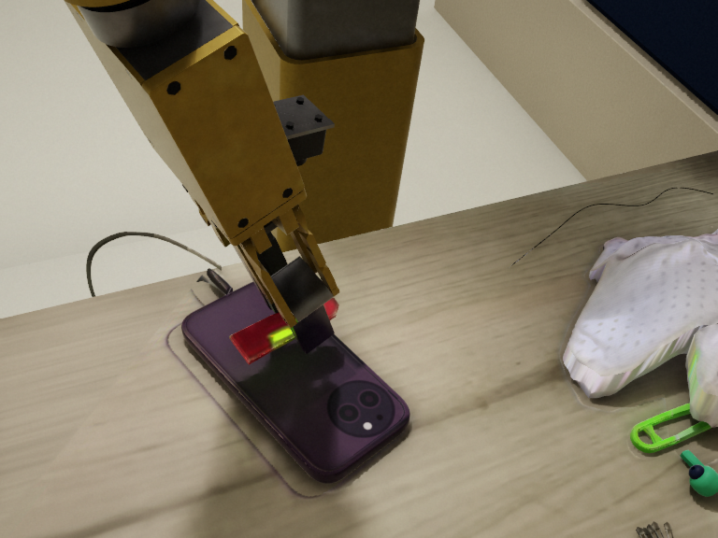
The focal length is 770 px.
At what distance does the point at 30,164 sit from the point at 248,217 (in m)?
1.588

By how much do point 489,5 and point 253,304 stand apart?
71.04 inches

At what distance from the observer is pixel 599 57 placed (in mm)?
1740

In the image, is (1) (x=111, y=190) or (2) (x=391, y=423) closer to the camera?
(2) (x=391, y=423)

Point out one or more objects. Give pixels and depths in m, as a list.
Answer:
- green rounded gadget [699,478]: 0.456 m
- thin grey cable [207,259]: 0.549 m

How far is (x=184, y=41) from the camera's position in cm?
26.6

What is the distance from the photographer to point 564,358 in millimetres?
524

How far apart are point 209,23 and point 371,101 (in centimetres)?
57.2

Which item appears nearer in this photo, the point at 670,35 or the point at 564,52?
the point at 670,35

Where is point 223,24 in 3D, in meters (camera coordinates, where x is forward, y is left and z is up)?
(0.267, 0.047, 0.085)

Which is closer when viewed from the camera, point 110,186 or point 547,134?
point 110,186

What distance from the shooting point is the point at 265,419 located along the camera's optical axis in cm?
46.0

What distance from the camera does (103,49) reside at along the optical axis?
28.9cm

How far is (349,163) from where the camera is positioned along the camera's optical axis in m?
0.882

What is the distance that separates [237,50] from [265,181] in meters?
0.064

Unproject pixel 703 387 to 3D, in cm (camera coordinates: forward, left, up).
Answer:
(47.9, -21.4, -7.4)

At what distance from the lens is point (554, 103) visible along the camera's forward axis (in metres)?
1.932

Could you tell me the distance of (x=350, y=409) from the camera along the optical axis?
18.56 inches
